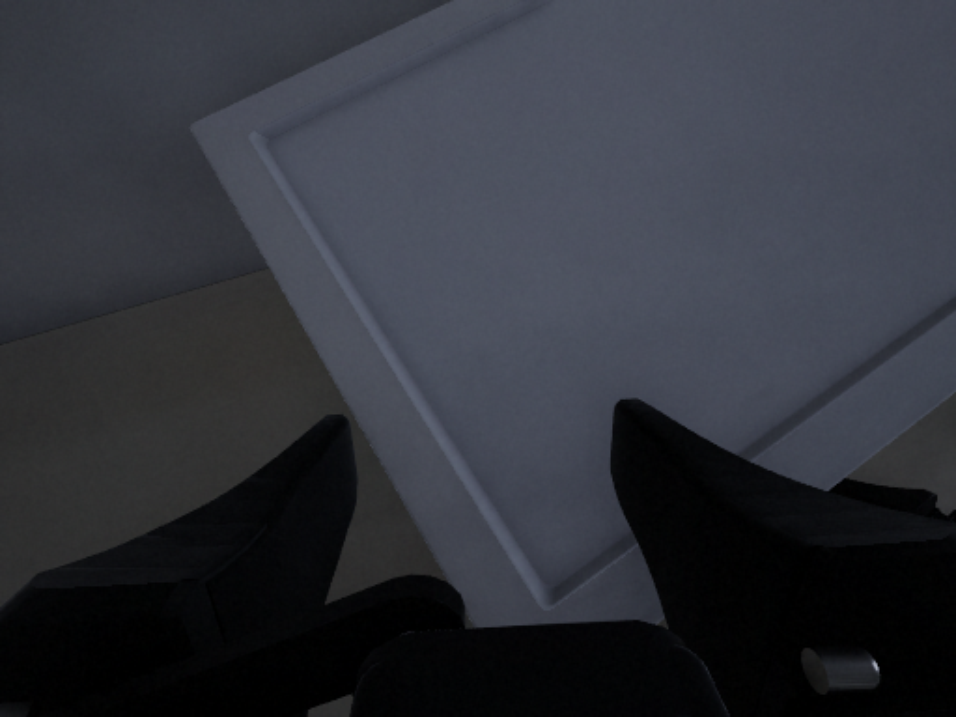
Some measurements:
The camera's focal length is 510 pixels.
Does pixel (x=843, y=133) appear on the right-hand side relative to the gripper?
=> yes
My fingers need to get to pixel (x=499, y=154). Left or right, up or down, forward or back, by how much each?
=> To get to pixel (x=499, y=154): 1.2 cm right, 6.2 cm up and 11.2 cm forward.
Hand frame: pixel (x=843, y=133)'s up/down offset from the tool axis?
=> A correction of 7.0 cm up.
